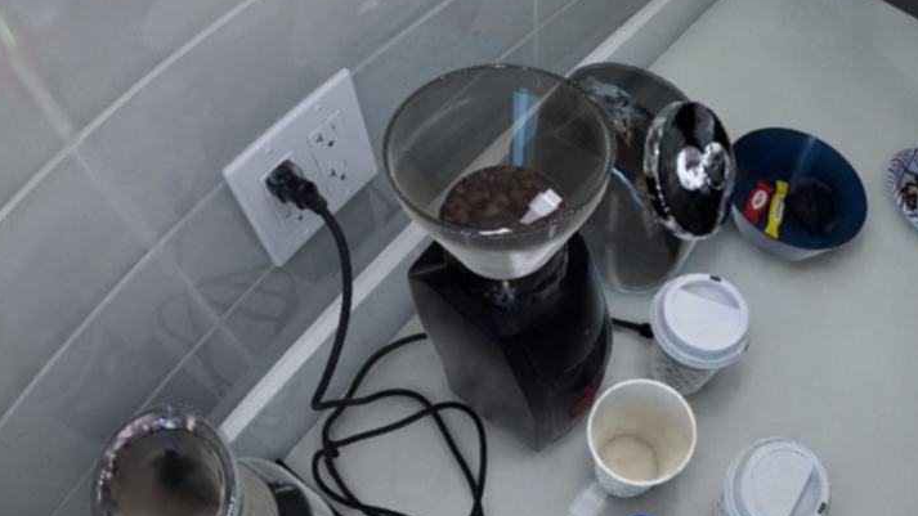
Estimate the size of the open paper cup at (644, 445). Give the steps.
Actual size ≈ 8.9 cm
Endpoints: (614, 384), (663, 482)
Apparent size = sqrt((663 - 614)^2 + (482 - 384)^2) = 110 px
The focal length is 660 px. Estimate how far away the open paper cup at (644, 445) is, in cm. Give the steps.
Depth = focal length * actual size / apparent size = 660 * 8.9 / 110 = 53.4 cm
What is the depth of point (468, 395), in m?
0.607
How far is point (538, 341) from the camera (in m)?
0.463
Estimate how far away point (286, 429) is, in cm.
58.7
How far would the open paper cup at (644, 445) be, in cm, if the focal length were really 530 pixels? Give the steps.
Depth = focal length * actual size / apparent size = 530 * 8.9 / 110 = 42.9 cm
